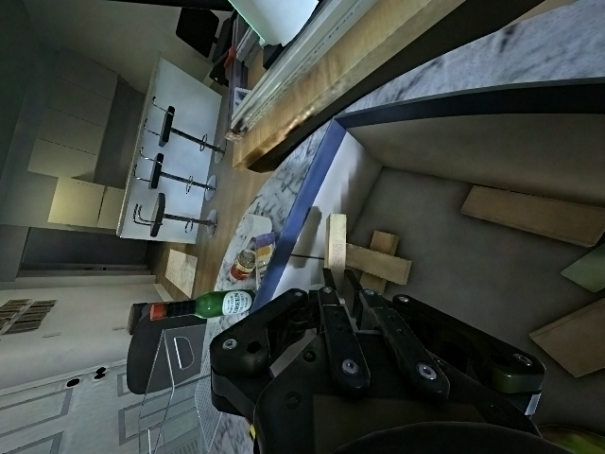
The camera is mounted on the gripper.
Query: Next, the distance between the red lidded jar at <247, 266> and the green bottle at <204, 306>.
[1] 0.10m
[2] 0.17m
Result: 1
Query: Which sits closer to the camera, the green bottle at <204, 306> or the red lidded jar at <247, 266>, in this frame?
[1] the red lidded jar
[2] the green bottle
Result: 2
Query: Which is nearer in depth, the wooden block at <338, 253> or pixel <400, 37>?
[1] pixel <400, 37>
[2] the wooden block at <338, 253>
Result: 2
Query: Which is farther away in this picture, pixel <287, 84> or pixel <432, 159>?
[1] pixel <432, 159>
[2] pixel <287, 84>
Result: 2
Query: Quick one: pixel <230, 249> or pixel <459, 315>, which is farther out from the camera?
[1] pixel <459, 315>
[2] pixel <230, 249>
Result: 2
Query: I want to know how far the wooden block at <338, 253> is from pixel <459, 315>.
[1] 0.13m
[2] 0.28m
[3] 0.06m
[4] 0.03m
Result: 1
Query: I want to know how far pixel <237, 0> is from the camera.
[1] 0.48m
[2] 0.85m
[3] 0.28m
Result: 3
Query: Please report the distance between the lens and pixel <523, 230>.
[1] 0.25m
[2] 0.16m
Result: 2
